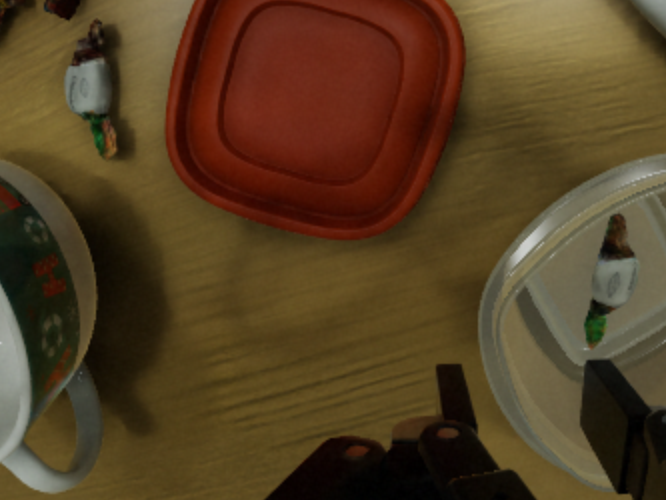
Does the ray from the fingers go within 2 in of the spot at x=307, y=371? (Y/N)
N
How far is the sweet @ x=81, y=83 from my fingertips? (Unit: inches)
around 8.1 in
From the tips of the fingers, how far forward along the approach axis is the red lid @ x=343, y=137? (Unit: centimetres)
around 9.2 cm
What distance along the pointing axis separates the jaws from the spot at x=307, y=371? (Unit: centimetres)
around 10.9 cm
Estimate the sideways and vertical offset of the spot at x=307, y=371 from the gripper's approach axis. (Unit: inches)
3.1 in left, 1.6 in down
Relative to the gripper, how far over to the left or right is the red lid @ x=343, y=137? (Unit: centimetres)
5.6 cm left
